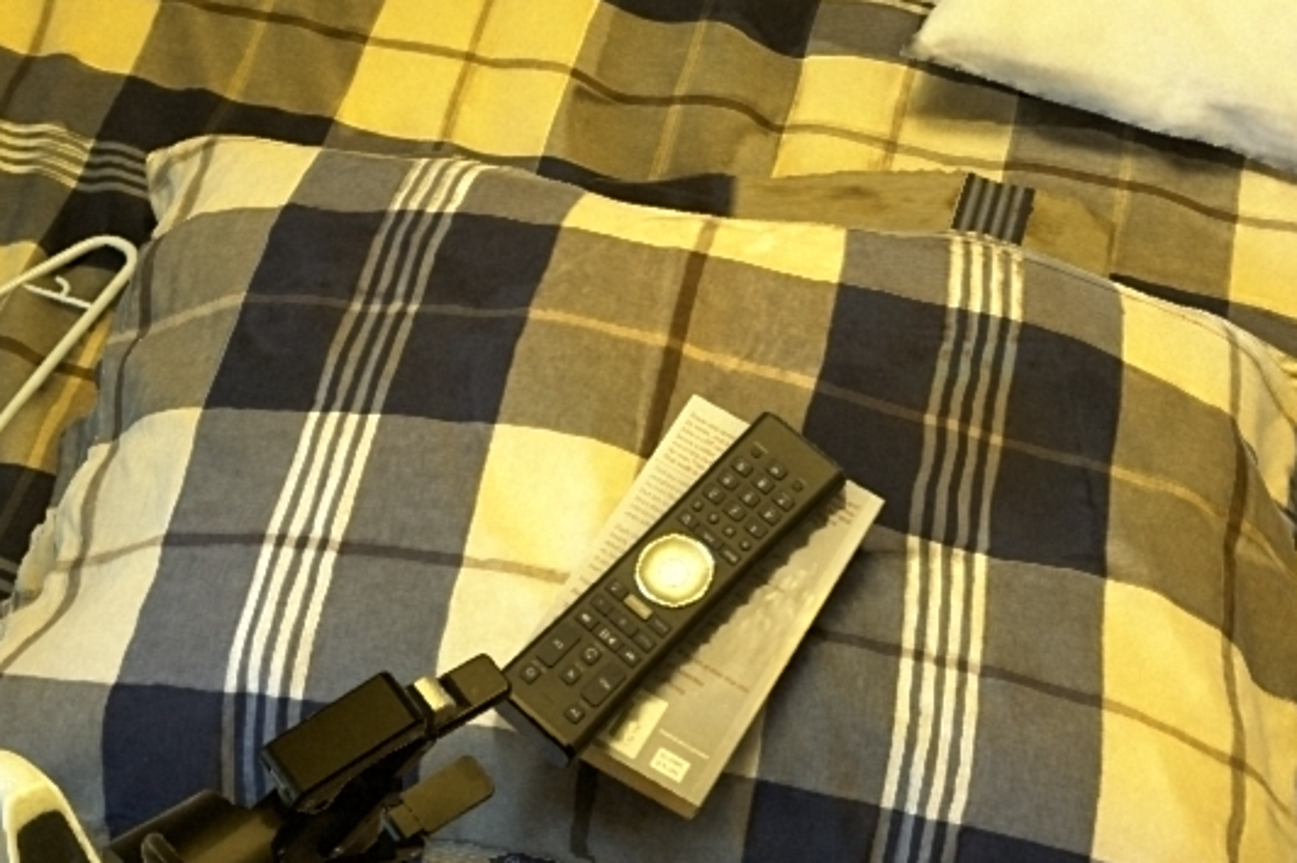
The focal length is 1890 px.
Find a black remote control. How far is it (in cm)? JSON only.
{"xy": [696, 537], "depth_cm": 85.0}
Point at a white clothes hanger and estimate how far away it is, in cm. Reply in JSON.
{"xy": [86, 247], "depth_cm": 118.1}
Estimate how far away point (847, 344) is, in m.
0.992
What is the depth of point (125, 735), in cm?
89.4
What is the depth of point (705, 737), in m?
0.834
